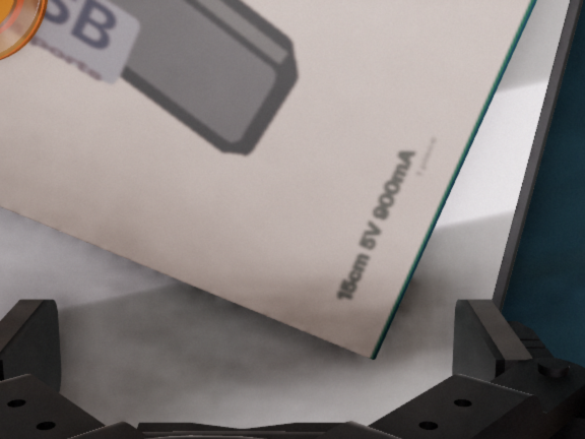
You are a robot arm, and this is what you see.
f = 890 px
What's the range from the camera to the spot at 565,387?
Roughly 14.1 cm

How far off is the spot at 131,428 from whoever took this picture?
Roughly 11.0 cm

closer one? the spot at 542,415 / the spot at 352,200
The spot at 542,415

